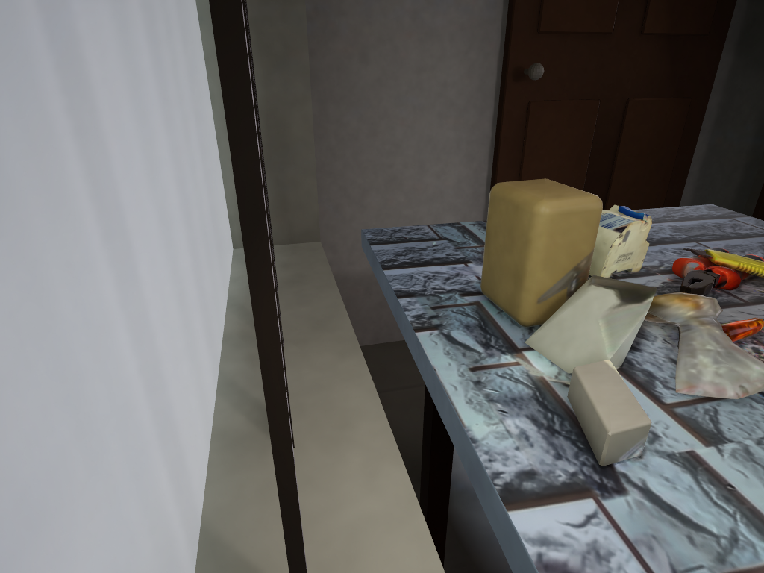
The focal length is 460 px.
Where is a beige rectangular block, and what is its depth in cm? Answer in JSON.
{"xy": [603, 424], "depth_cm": 29.6}
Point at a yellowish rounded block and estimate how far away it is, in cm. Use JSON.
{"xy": [524, 266], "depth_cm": 43.2}
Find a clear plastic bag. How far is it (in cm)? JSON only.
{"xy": [697, 363], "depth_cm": 38.6}
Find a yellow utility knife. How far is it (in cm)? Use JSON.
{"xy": [724, 257], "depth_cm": 53.7}
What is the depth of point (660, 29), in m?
1.567
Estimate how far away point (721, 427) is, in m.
0.335
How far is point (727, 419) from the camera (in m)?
0.342
